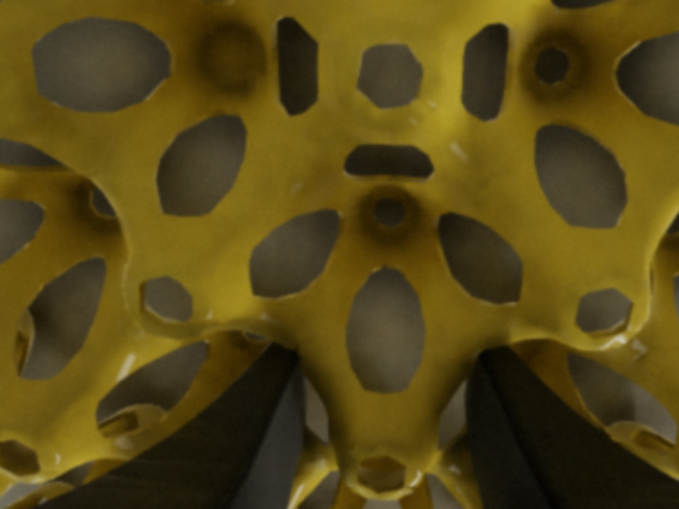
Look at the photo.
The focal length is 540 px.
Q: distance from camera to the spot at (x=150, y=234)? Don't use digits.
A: Four inches.
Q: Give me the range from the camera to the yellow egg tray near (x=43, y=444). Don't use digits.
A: Four inches.
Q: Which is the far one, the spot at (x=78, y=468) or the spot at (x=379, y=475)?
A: The spot at (x=78, y=468).
